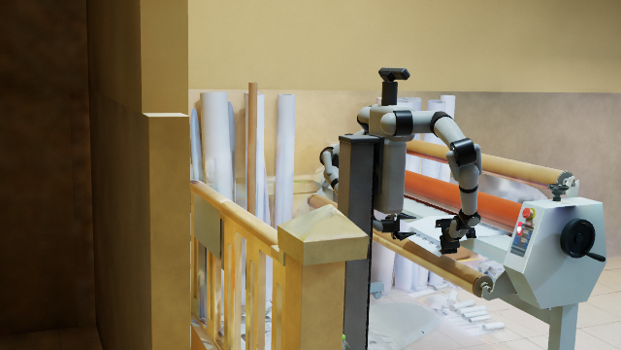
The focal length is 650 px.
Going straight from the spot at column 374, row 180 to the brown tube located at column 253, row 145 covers 4.3 ft.
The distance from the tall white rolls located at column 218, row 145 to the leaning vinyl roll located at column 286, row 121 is 1.5 ft.
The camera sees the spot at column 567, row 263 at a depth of 7.8 ft.
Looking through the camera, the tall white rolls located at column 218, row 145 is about 12.0 ft away.
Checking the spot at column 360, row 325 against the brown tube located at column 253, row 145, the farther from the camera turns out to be the brown tube located at column 253, row 145.
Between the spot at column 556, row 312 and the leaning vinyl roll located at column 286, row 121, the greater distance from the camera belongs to the leaning vinyl roll located at column 286, row 121.
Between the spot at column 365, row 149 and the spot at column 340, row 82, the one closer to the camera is the spot at column 365, row 149.
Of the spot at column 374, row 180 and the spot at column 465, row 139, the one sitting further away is the spot at column 374, row 180.
